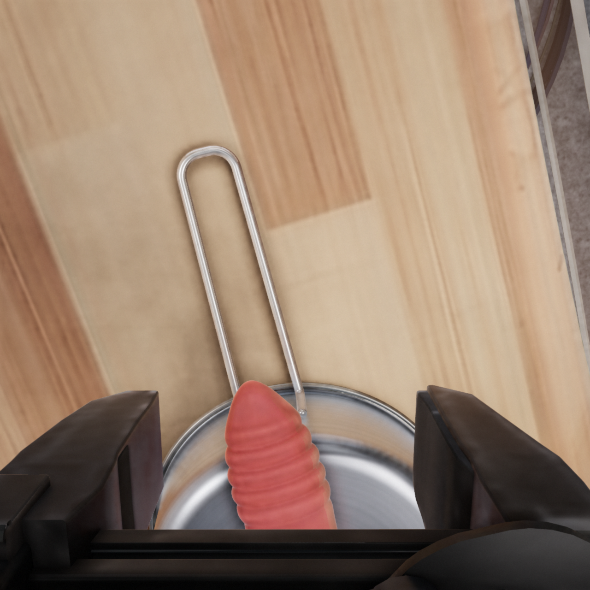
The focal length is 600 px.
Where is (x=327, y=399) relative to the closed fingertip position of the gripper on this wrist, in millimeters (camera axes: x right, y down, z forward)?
(12, 2, 54)

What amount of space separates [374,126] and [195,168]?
0.051 metres

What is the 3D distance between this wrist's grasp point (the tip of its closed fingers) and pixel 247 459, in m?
0.024

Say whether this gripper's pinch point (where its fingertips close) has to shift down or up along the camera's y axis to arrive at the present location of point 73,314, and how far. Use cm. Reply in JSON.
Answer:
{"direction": "up", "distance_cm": 2.3}

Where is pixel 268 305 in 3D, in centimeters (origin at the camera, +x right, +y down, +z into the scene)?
(-0.8, 0.3, 17.5)

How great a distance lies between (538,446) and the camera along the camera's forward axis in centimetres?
9.2

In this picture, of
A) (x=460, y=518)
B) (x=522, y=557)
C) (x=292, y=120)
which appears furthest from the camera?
(x=292, y=120)

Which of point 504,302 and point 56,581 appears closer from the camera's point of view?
point 56,581

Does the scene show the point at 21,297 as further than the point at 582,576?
Yes

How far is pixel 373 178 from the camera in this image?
0.167 m

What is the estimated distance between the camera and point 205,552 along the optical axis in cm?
8.4

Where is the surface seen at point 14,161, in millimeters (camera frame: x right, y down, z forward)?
(-77, -37, 164)

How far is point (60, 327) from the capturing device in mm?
175

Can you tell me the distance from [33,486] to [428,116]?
0.434ft

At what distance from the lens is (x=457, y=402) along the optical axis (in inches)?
4.36

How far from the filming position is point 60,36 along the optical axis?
15.7 cm

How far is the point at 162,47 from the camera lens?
15.8cm

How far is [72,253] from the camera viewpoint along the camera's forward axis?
0.170m

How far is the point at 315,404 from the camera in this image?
0.568 ft

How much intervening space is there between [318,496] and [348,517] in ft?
0.066

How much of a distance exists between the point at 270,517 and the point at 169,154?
0.099 meters

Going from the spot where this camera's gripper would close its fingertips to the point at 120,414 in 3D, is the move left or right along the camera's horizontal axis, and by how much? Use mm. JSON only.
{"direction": "left", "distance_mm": 29}

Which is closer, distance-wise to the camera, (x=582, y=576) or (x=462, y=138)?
(x=582, y=576)

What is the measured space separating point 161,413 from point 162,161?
7.5cm

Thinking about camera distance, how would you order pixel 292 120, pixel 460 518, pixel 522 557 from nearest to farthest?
pixel 522 557
pixel 460 518
pixel 292 120

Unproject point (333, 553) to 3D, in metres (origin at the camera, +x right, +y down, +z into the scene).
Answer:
(0.005, 0.036, 0.084)

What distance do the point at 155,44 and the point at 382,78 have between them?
61 mm
